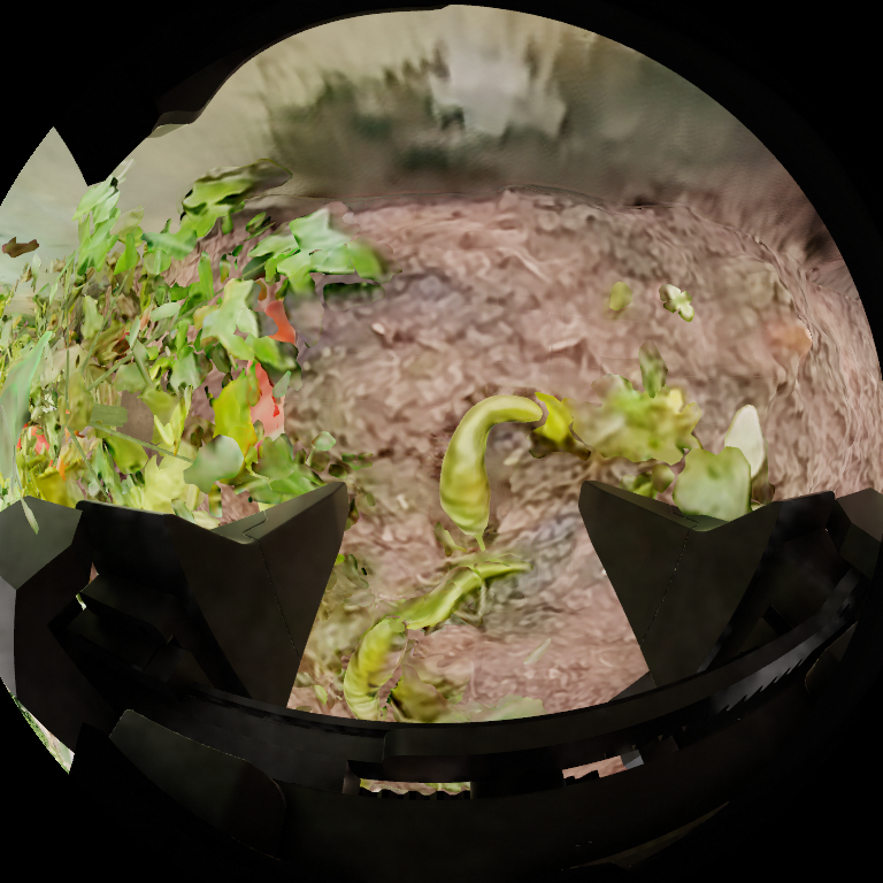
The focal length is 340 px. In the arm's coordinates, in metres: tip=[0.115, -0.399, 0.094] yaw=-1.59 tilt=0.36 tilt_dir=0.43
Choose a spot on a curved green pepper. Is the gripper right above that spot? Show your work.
Curved green pepper: at (373, 647)
Where the gripper would land: (470, 491)
Error right in the image ≈ -0.047 m
Error up in the image ≈ -0.083 m
Image right, in the arm's axes = (cos(yaw), sin(yaw)) = (cos(-1.59), sin(-1.59)) = (-0.019, -1.000)
Image up, in the arm's axes = (-sin(yaw), cos(yaw)) = (1.000, -0.019)
Move = error right · image right + error up · image up = -0.047 · (-0.019, -1.000) + (-0.083) · (1.000, -0.019) = (-0.082, 0.049) m
New position = tip + move = (0.115, -0.399) + (-0.082, 0.049) = (0.033, -0.350) m
Distance to move = √((-0.082)² + 0.049²) = 0.096 m
Lined up (within 0.02 m)? 0.096 ≥ 0.02, so no
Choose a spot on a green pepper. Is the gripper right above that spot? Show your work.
Green pepper: at (466, 500)
Where the gripper would land: (470, 491)
Error right in the image ≈ -0.002 m
Error up in the image ≈ -0.003 m
Image right, in the arm's axes = (cos(yaw), sin(yaw)) = (cos(-1.59), sin(-1.59)) = (-0.019, -1.000)
Image up, in the arm's axes = (-sin(yaw), cos(yaw)) = (1.000, -0.019)
Move = error right · image right + error up · image up = -0.002 · (-0.019, -1.000) + (-0.003) · (1.000, -0.019) = (-0.003, 0.002) m
New position = tip + move = (0.115, -0.399) + (-0.003, 0.002) = (0.112, -0.397) m
Distance to move = √((-0.003)² + 0.002²) = 0.004 m
Lined up (within 0.02 m)? 0.004 < 0.02, so yes
